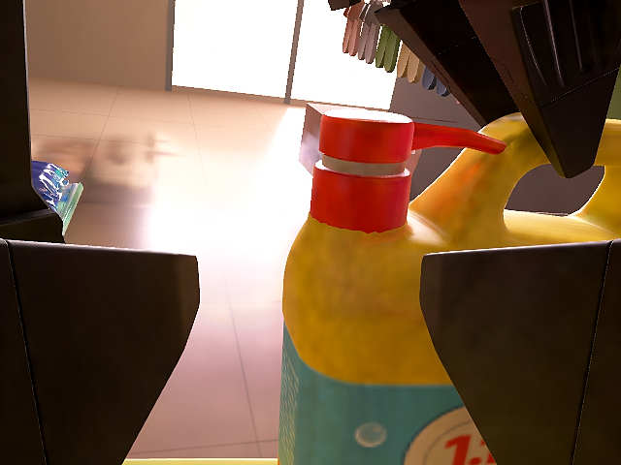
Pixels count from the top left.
**Question:** Depth estimate for the point at (462, 390), please. In mm, please. Return JSON.
**Answer:** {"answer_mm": 76}

**Question:** Depth estimate for the point at (359, 292), please. In mm, please. Return JSON.
**Answer:** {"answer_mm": 149}

**Question:** Depth estimate for the point at (501, 397), please. In mm, please. Return JSON.
**Answer:** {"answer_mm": 65}

**Question:** Depth estimate for the point at (38, 188), please. In mm, please. Return JSON.
**Answer:** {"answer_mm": 1755}

**Question:** Depth estimate for the point at (575, 68), please. In mm, please. Return JSON.
**Answer:** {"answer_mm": 143}

